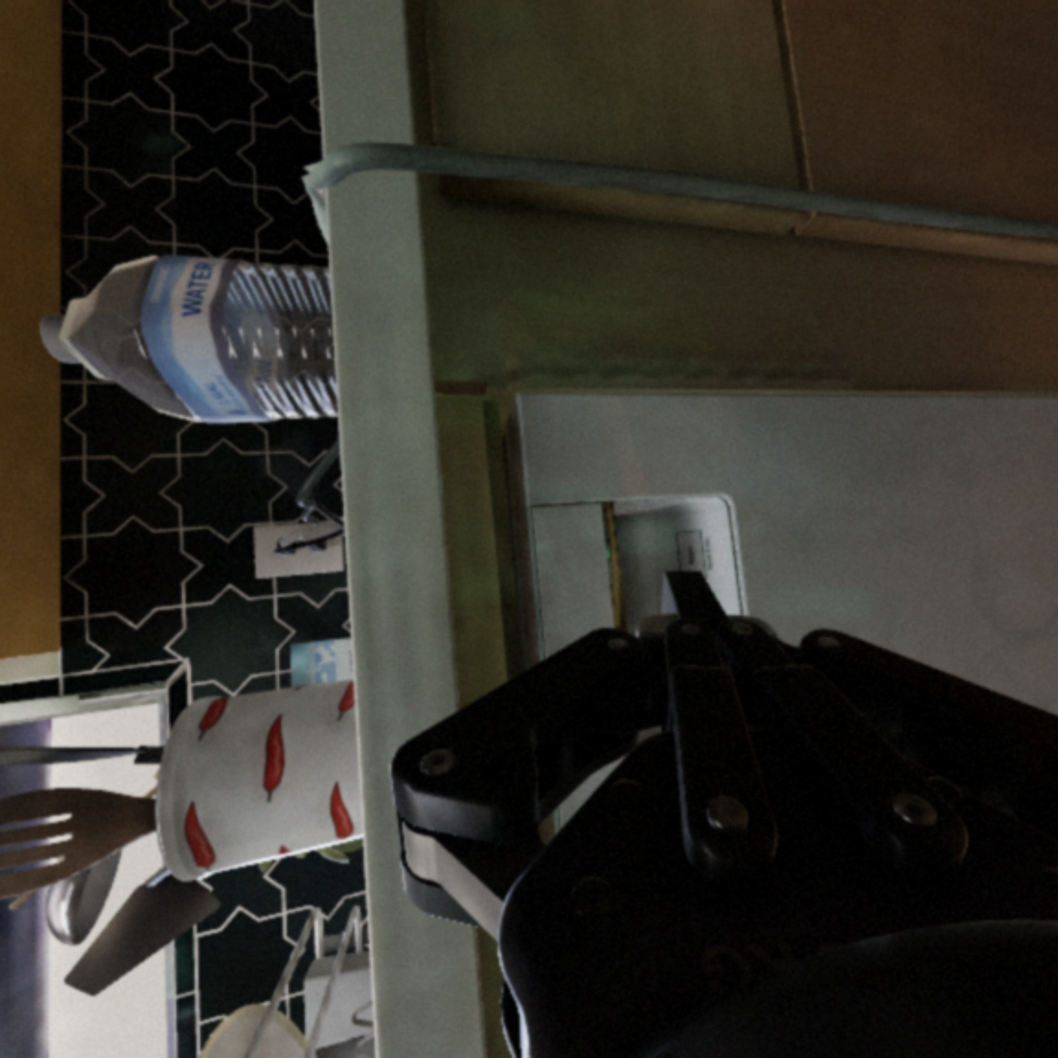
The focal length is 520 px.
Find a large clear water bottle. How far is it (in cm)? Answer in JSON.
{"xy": [186, 344], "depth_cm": 45.6}
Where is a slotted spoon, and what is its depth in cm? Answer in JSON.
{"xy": [114, 818], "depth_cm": 36.9}
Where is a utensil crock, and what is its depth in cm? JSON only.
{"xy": [236, 766], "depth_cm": 39.0}
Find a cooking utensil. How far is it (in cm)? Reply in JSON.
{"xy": [177, 906], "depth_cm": 39.0}
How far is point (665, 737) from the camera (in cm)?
9.1
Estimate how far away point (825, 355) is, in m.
0.312
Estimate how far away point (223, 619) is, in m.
0.730
